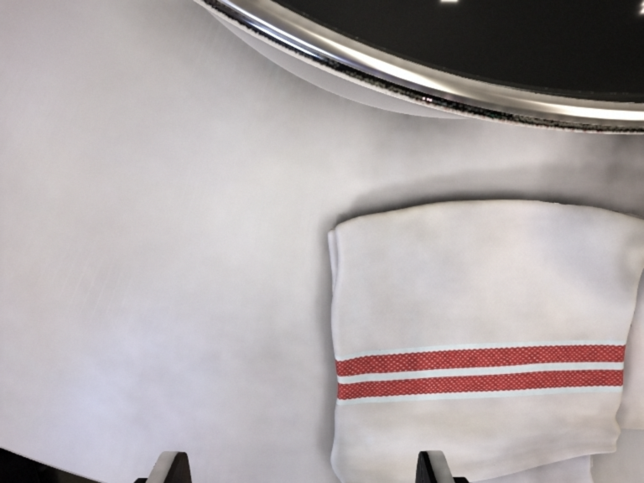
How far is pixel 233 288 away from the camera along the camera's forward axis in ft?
0.587

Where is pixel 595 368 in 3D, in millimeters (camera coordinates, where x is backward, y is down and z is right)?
(-178, 63, 137)

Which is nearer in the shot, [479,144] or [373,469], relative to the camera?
[479,144]

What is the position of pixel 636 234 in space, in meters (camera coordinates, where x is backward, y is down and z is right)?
(-0.151, -0.003, 0.133)

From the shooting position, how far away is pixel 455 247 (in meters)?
0.160

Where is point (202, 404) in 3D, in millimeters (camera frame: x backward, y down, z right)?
(-200, 92, -67)

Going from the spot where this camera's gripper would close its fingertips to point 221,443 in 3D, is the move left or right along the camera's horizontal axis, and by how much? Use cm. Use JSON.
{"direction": "left", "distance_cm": 5.3}

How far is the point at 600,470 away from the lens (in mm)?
214

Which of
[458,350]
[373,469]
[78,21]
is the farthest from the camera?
[373,469]

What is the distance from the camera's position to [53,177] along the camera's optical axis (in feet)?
0.533

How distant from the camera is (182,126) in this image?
155 millimetres

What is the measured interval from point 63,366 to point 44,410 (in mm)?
34

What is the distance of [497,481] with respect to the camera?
206 millimetres

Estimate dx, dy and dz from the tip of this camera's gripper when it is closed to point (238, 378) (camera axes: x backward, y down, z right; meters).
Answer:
(-0.077, 0.007, -0.040)

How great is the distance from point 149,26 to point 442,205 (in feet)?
0.463

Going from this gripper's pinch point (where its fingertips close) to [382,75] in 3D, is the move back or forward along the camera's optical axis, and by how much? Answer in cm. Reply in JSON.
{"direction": "back", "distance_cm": 7.3}

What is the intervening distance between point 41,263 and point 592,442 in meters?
0.302

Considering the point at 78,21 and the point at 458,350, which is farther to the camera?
the point at 458,350

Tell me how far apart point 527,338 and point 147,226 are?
191 millimetres

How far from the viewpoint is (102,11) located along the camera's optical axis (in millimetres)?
142

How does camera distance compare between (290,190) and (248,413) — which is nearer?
(290,190)

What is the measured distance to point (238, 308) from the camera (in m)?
0.182

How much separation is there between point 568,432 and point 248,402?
0.175 m

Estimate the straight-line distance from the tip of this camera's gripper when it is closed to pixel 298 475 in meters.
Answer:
0.123

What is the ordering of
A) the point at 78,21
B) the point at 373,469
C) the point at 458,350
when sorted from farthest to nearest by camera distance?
1. the point at 373,469
2. the point at 458,350
3. the point at 78,21

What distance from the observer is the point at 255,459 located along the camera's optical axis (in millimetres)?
212

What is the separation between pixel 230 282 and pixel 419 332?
0.316 feet
